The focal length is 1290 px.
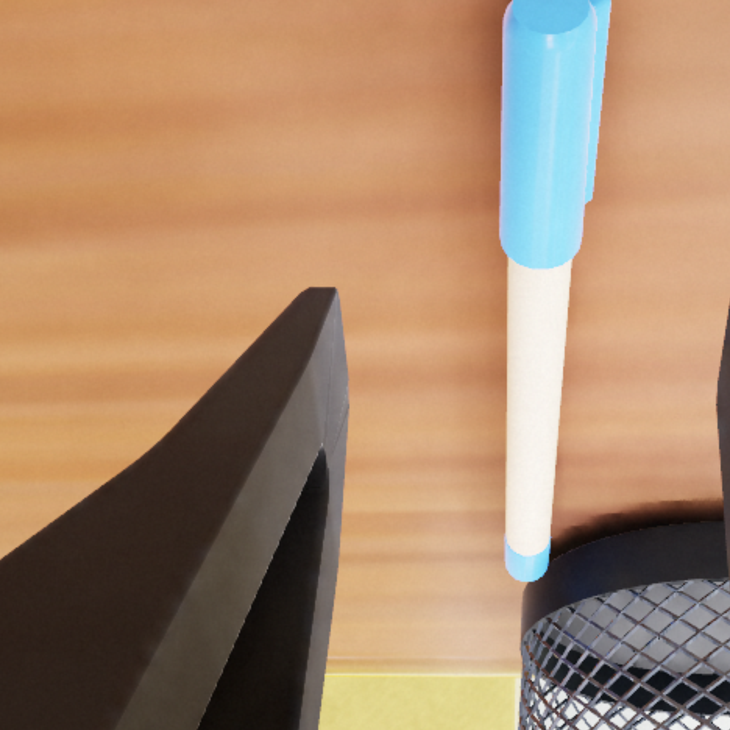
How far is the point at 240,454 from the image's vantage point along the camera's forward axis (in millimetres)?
85

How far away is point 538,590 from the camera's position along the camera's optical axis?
0.248 m

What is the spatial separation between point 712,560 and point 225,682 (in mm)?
137

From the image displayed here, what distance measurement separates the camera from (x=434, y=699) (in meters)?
1.285

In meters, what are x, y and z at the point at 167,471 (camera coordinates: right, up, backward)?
(-0.012, -0.007, -0.083)

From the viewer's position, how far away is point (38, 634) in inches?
2.65

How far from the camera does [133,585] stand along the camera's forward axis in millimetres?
71

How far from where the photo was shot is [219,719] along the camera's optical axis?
4.10 inches

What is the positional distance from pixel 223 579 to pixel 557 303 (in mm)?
88

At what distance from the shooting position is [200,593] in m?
0.074

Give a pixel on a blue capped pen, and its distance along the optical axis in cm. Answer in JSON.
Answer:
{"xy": [534, 211], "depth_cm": 14.0}

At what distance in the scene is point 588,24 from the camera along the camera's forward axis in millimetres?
119

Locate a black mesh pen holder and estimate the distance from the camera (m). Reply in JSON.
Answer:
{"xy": [668, 621], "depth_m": 0.265}

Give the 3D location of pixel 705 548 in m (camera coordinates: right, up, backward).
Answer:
(0.059, -0.032, -0.223)

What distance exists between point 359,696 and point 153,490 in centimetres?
126.0

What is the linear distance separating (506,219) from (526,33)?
0.030 metres
